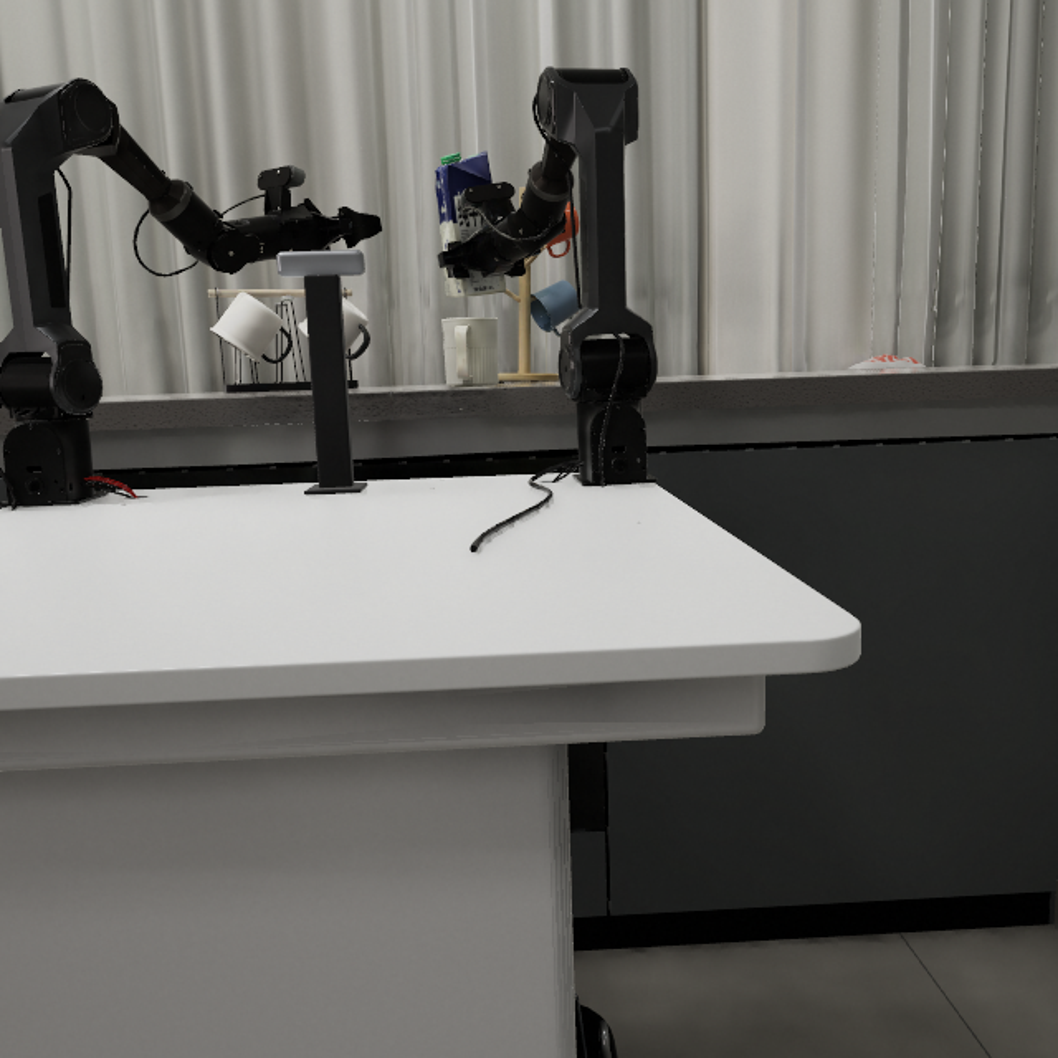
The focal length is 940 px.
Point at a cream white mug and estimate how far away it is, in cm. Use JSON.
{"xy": [473, 359], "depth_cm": 134.8}
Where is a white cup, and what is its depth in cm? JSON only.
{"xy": [242, 331], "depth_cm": 156.4}
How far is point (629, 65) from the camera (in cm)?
180.3
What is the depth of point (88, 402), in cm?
99.3
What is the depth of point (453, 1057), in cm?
52.6
